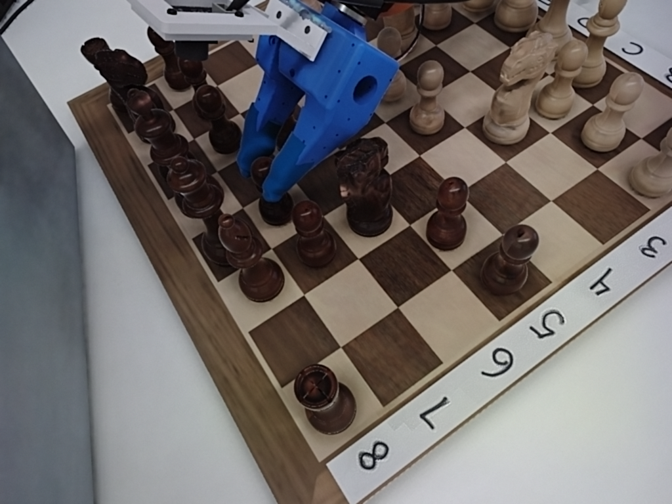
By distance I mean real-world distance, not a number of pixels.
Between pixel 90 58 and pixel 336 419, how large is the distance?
0.297 meters

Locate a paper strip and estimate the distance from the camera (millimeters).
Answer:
[467, 382], 244 millimeters

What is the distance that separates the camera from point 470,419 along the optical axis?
237 millimetres

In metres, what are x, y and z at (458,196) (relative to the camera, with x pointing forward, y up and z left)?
(0.243, 0.029, -0.064)

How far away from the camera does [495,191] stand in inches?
11.81

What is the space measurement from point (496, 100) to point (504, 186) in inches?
2.12

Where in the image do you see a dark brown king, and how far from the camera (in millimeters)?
(164, 137), 260 millimeters

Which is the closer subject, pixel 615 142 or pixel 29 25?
pixel 615 142

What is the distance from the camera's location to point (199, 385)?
10.80 inches

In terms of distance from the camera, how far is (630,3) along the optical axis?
0.387 m

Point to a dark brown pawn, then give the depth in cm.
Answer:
(441, 226), 26.9 cm

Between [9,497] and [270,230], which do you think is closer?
[9,497]

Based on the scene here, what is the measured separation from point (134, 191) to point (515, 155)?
265mm

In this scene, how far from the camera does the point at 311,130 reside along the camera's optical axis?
0.234 meters

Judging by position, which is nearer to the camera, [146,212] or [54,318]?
[54,318]

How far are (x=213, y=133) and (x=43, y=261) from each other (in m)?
0.135

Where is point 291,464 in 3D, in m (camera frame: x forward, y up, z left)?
(0.236, -0.108, 0.022)

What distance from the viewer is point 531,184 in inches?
11.78

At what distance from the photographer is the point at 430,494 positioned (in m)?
0.234

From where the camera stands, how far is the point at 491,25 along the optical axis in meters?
0.375
